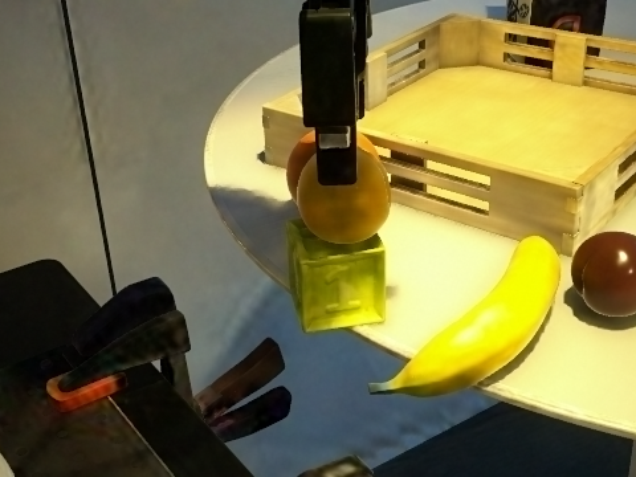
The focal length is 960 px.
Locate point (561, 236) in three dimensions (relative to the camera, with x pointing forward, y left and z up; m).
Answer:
(0.668, -0.167, 0.001)

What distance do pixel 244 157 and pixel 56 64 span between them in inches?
21.54

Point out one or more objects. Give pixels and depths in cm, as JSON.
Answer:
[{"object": "dark red fruit", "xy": [632, 285], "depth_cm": 57.7}, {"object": "wooden tray", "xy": [465, 134], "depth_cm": 84.7}, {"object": "yellow banana", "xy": [506, 305], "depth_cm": 55.1}]

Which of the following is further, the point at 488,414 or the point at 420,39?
the point at 488,414

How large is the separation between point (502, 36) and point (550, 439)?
1.312 metres

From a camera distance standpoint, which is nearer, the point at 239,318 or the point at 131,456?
the point at 131,456

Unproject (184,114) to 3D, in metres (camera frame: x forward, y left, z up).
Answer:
(1.424, 0.198, 0.184)

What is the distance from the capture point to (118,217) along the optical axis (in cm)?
142.7

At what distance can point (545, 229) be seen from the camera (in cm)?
67.4

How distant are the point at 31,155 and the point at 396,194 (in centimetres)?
72.8

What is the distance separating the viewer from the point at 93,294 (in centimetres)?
145.4

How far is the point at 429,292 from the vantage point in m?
0.641

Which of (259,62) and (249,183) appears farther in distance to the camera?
(259,62)

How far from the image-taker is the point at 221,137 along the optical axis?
88.2 centimetres

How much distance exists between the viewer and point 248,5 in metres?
1.415

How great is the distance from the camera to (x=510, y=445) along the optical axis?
206.0cm

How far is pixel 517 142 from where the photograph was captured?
827 mm

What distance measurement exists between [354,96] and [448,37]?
0.527 meters
